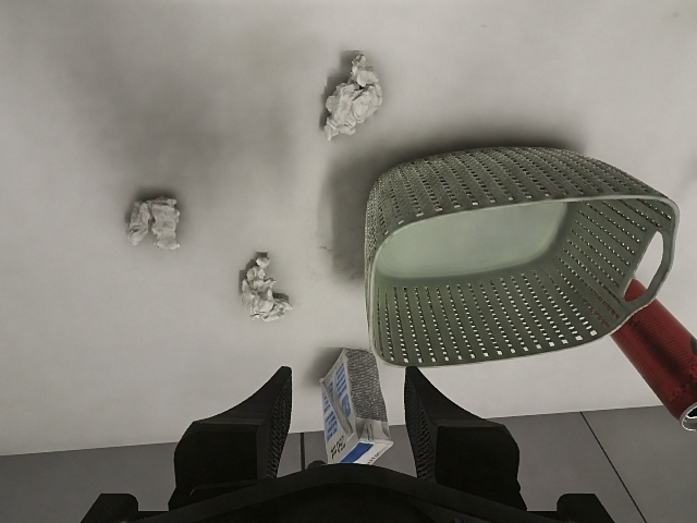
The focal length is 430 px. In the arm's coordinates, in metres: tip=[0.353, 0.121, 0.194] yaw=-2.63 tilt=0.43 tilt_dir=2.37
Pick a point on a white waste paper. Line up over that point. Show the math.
White waste paper: at (269, 306)
Where the gripper would land: (318, 189)
Error right in the picture ≈ -0.048 m
Error up in the picture ≈ -0.089 m
Picture right, in the arm's axes = (cos(yaw), sin(yaw)) = (cos(-2.63), sin(-2.63)) = (-0.872, -0.490)
Picture up, in the arm's axes = (-sin(yaw), cos(yaw)) = (0.490, -0.872)
Move = error right × picture right + error up × picture up = -0.048 × (-0.872, -0.490) + (-0.089) × (0.490, -0.872) = (-0.002, 0.101) m
Target = tip + move = (0.353, 0.121) + (-0.002, 0.101) = (0.351, 0.222) m
Distance to move = √((-0.002)² + 0.101²) = 0.101 m
Lined up to begin with (within 0.02 m)? 0.101 ≥ 0.02, so no
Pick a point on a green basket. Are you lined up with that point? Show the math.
Green basket: at (482, 192)
Where the gripper would land: (318, 189)
Error right in the picture ≈ 0.099 m
Error up in the picture ≈ 0.036 m
Picture right, in the arm's axes = (cos(yaw), sin(yaw)) = (cos(-2.63), sin(-2.63)) = (-0.872, -0.490)
Picture up, in the arm's axes = (-sin(yaw), cos(yaw)) = (0.490, -0.872)
Move = error right × picture right + error up × picture up = 0.099 × (-0.872, -0.490) + 0.036 × (0.490, -0.872) = (-0.069, -0.080) m
Target = tip + move = (0.353, 0.121) + (-0.069, -0.080) = (0.284, 0.041) m
Distance to move = √((-0.069)² + (-0.080)²) = 0.106 m
Lined up (within 0.02 m)? 0.106 ≥ 0.02, so no
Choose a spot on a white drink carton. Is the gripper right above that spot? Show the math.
White drink carton: at (357, 437)
Where the gripper would land: (318, 189)
Error right in the picture ≈ 0.020 m
Error up in the picture ≈ -0.198 m
Picture right, in the arm's axes = (cos(yaw), sin(yaw)) = (cos(-2.63), sin(-2.63)) = (-0.872, -0.490)
Picture up, in the arm's axes = (-sin(yaw), cos(yaw)) = (0.490, -0.872)
Move = error right × picture right + error up × picture up = 0.020 × (-0.872, -0.490) + (-0.198) × (0.490, -0.872) = (-0.114, 0.163) m
Target = tip + move = (0.353, 0.121) + (-0.114, 0.163) = (0.239, 0.284) m
Distance to move = √((-0.114)² + 0.163²) = 0.199 m
Lined up (within 0.02 m)? 0.199 ≥ 0.02, so no
